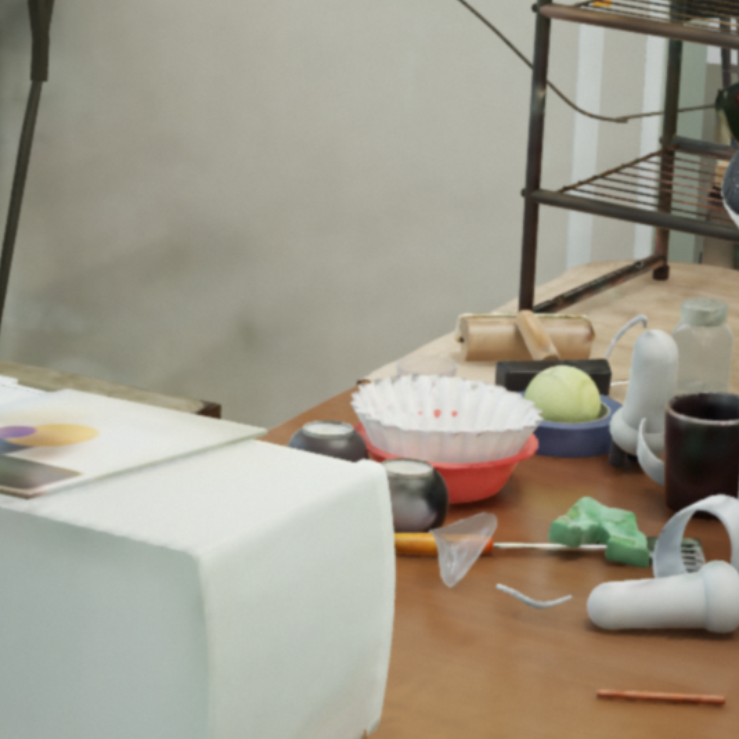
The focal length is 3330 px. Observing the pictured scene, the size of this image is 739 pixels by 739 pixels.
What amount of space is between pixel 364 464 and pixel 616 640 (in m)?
0.362

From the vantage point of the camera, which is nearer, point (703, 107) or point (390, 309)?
point (703, 107)

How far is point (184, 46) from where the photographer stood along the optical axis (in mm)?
4630

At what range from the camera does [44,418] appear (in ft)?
7.147

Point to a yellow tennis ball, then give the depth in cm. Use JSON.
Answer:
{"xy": [552, 393], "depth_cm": 281.2}

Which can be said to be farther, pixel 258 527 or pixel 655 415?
pixel 655 415

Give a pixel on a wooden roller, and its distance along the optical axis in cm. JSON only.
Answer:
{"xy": [568, 335], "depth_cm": 304.7}

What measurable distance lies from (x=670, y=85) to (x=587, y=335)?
1.186 feet

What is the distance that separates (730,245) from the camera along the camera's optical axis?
3608 mm

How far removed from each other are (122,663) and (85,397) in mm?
278

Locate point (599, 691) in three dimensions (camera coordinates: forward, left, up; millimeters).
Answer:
(2306, -160, -223)

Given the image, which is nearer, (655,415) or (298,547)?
(298,547)

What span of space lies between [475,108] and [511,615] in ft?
6.954

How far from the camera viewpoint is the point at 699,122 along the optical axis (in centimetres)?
460.8

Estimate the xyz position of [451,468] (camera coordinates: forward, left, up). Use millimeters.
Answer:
(2637, -65, -78)

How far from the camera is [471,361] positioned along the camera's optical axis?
3.052 m

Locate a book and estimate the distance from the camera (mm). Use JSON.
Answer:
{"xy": [82, 449], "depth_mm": 2122}

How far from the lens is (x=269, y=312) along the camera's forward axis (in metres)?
4.690

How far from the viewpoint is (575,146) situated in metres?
4.458

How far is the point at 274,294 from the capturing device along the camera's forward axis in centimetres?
468.0
